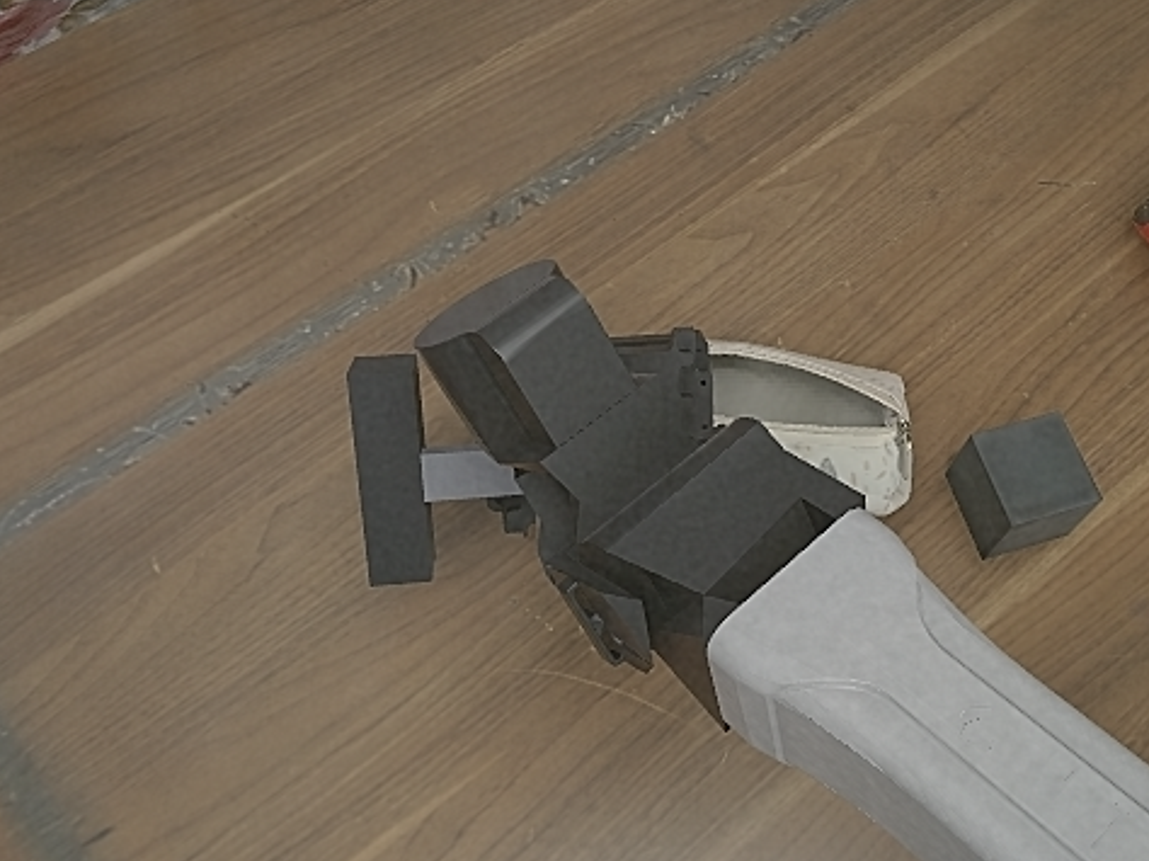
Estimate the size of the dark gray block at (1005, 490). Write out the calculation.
Actual size: about 7.1 cm
Opposite edges: (960, 510), (1083, 457)
Size in pixels = sqrt((1083 - 960)^2 + (510 - 457)^2) = 134 px
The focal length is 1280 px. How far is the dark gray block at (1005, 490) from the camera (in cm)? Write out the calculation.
Distance = focal length * actual size / size in pixels = 1280 * 7.1 / 134 = 67.8 cm
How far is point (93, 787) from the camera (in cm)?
59.0
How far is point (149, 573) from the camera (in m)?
0.639
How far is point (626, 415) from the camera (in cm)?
42.3
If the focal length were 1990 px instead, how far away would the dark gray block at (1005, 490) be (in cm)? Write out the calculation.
Distance = focal length * actual size / size in pixels = 1990 * 7.1 / 134 = 105.4 cm
